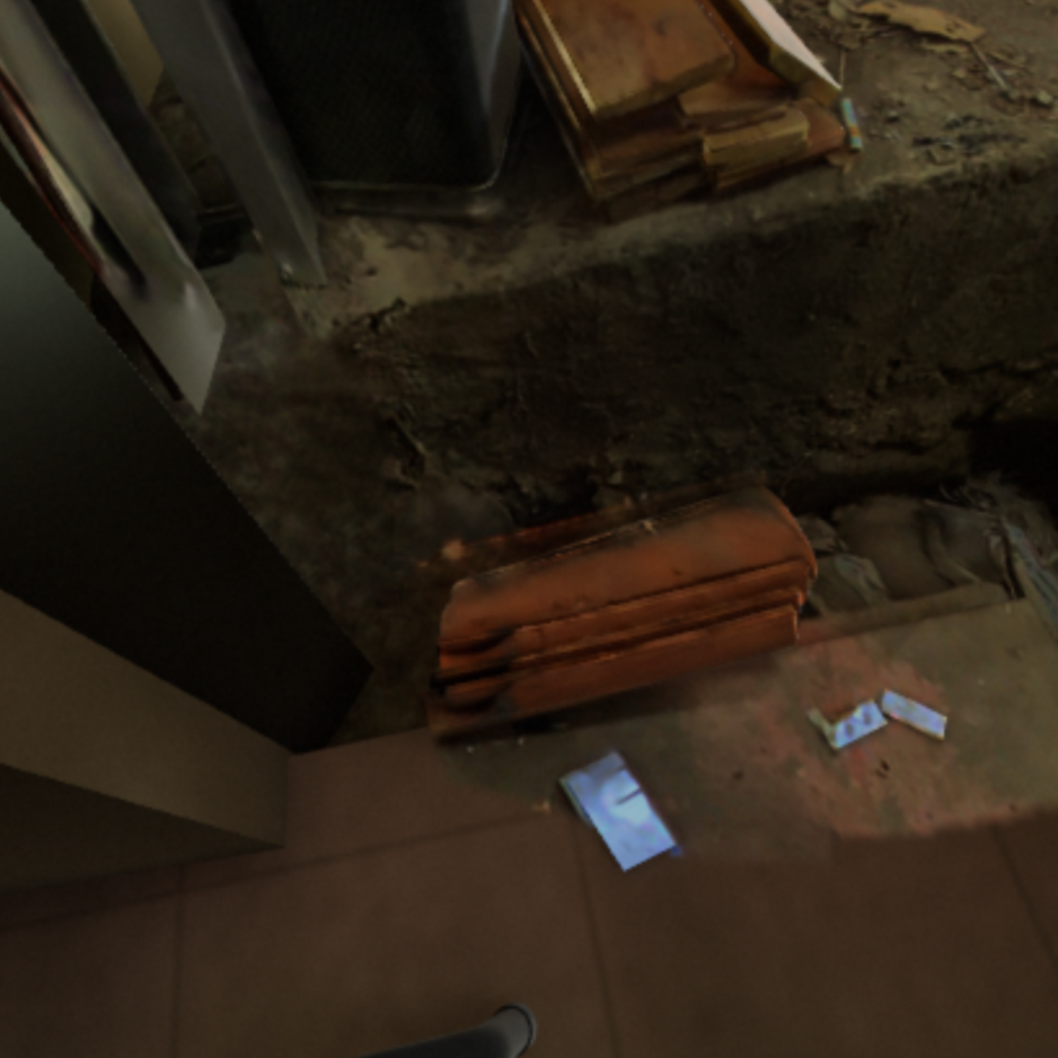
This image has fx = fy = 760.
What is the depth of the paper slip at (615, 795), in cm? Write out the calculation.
Real span ~ 7.8 cm
Edge pixels: (595, 763), (653, 855)
Span in the image = sqrt((653 - 595)**2 + (855 - 763)**2) = 109 px
Depth = focal length * real span / span in the image = 760 * 7.8 / 109 = 54.4 cm
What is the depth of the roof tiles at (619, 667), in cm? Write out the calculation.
Real span ~ 28.5 cm
Edge pixels: (424, 714), (796, 626)
Span in the image = sqrt((796 - 424)**2 + (714 - 626)**2) = 382 px
Depth = focal length * real span / span in the image = 760 * 28.5 / 382 = 56.7 cm
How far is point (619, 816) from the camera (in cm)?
57.2
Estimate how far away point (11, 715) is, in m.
0.322
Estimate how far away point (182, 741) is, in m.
0.457
